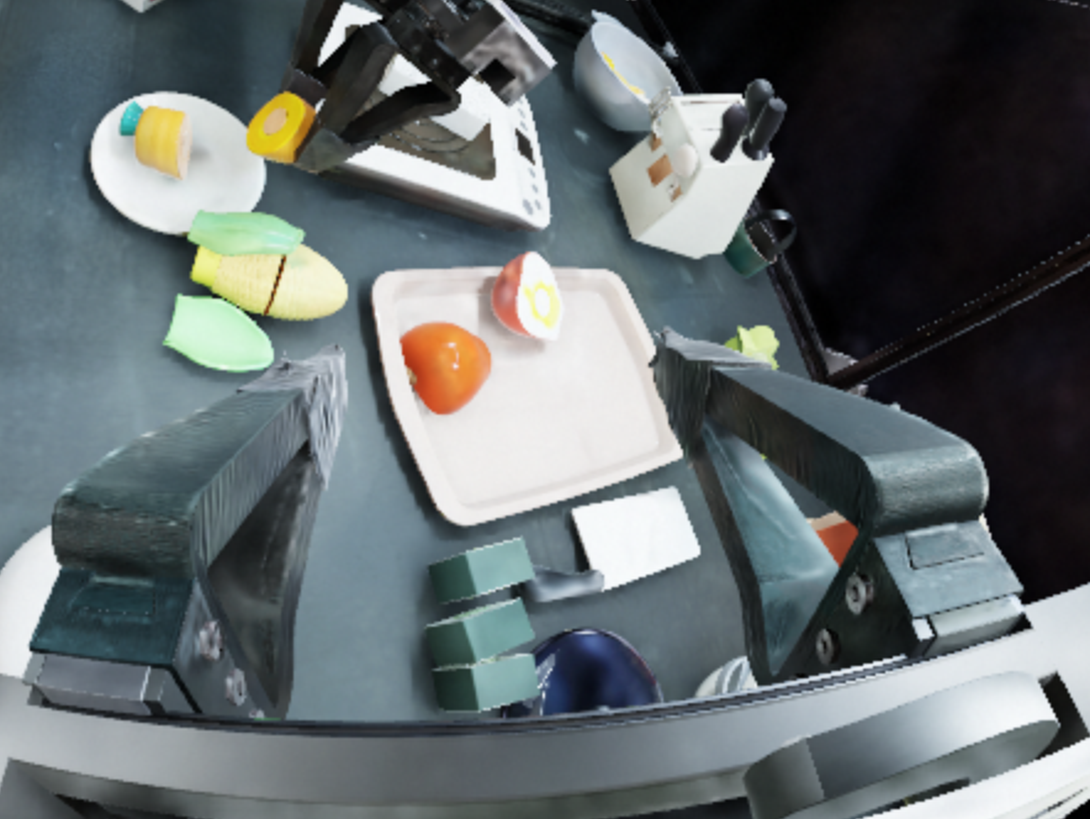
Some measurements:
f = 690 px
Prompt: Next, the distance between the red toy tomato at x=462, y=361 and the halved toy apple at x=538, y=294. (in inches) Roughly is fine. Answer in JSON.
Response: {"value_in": 3}

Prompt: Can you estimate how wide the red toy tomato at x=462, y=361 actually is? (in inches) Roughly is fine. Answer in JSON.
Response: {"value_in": 2}

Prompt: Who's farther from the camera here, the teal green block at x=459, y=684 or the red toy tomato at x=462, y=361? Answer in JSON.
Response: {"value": "red toy tomato"}

